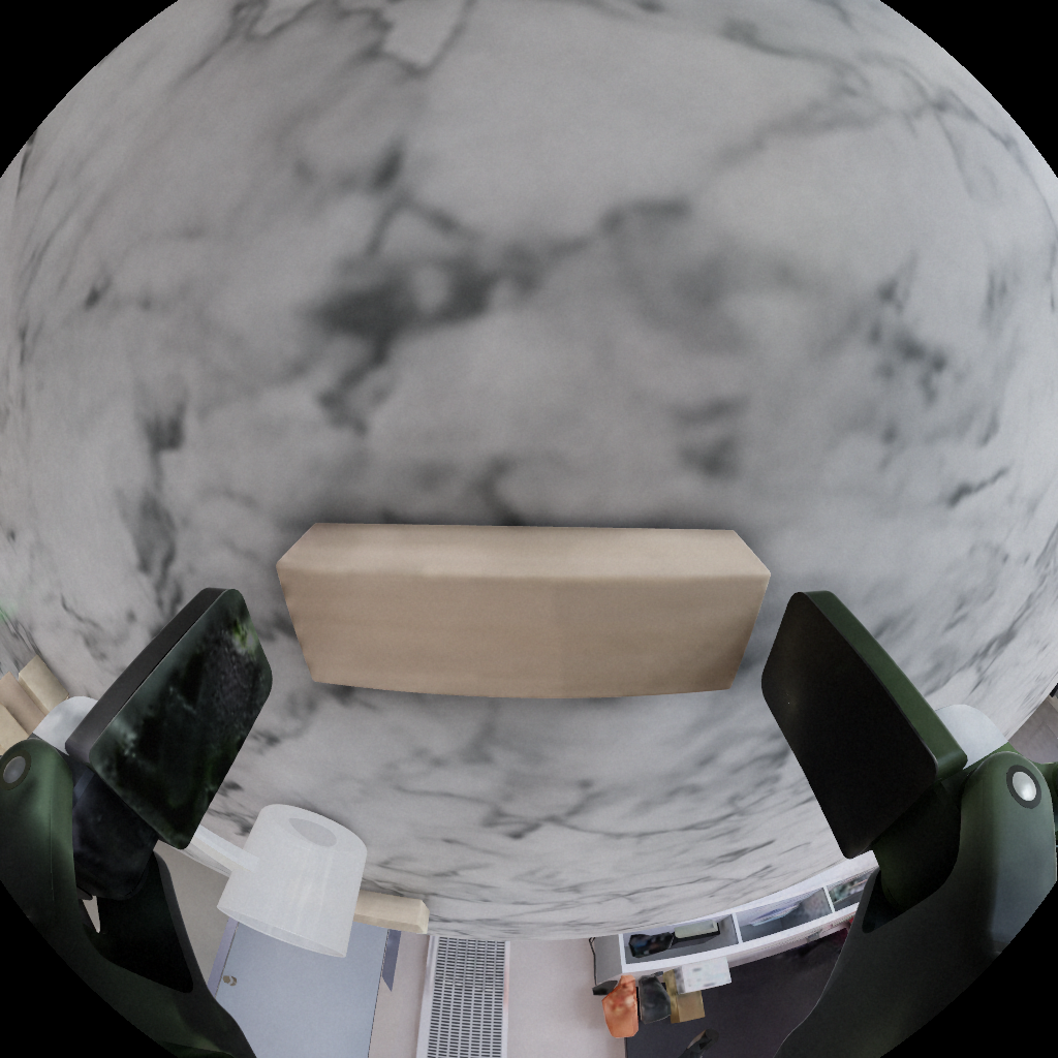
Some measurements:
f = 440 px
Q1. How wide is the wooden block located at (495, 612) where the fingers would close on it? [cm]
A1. 2.8

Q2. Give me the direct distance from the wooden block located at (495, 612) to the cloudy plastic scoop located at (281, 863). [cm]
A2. 12.7

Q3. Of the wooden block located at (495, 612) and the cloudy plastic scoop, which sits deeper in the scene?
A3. cloudy plastic scoop

